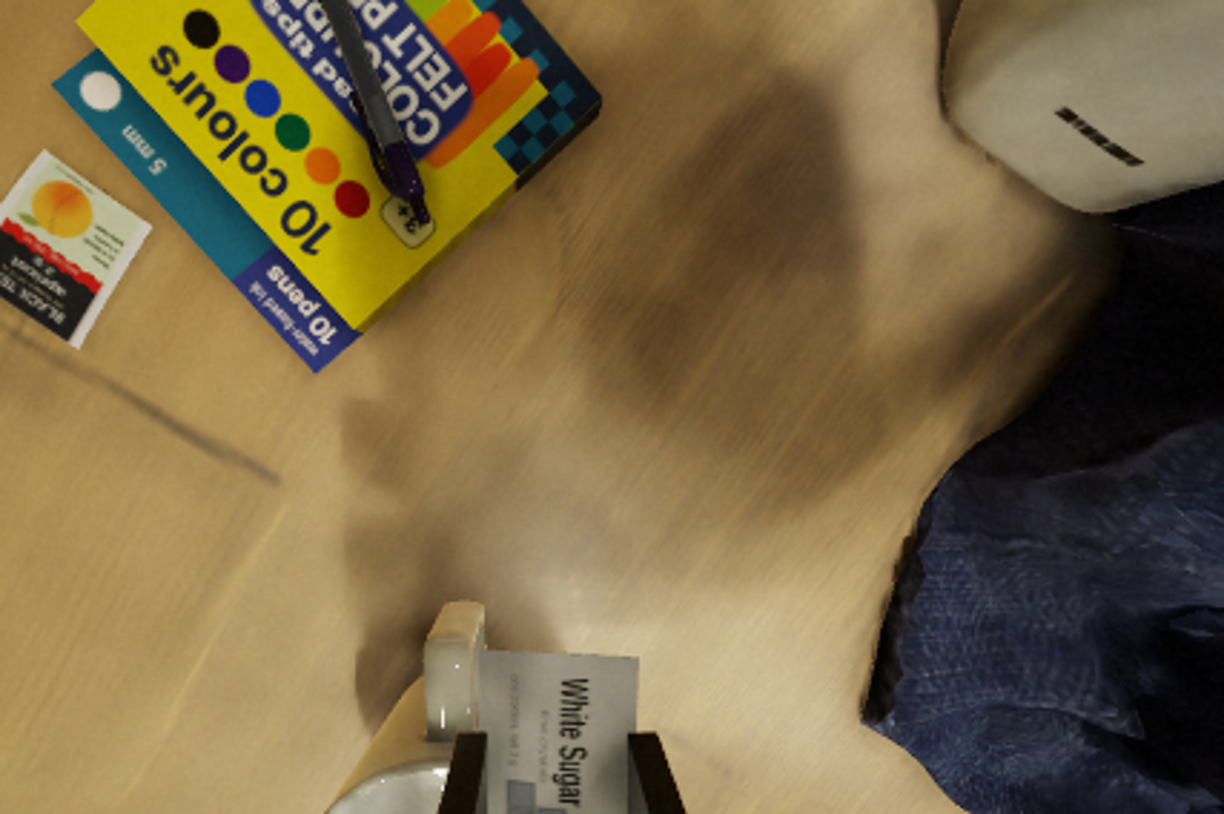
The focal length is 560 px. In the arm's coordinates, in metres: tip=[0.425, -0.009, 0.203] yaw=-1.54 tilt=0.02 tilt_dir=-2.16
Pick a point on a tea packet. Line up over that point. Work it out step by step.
Tea packet: at (61, 285)
Spot straight below the gripper: (543, 586)
Gap right in the image ≈ -0.206 m
Gap up in the image ≈ 0.134 m
Image right, in the arm's axes = (cos(yaw), sin(yaw)) = (cos(-1.54), sin(-1.54)) = (0.031, -1.000)
Image up, in the arm's axes = (-sin(yaw), cos(yaw)) = (1.000, 0.031)
Move = gap right × image right + gap up × image up = -0.206 × (0.031, -1.000) + 0.134 × (1.000, 0.031) = (0.128, 0.210) m
Goal = tip + move = (0.425, -0.009) + (0.128, 0.210) = (0.553, 0.201) m
Distance to move = √(0.128² + 0.210²) = 0.246 m
Already lined up (within 0.02 m)? 0.246 ≥ 0.02, so no
